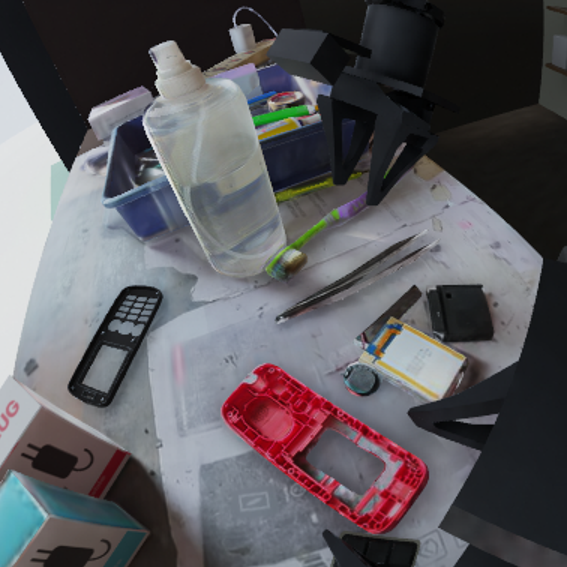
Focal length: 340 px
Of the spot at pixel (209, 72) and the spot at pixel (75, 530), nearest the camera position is the spot at pixel (75, 530).
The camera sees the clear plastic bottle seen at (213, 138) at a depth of 7.5 inches.
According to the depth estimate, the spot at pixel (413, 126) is 8.4 inches from the camera.
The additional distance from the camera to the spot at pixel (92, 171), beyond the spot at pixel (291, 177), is 5.5 inches.
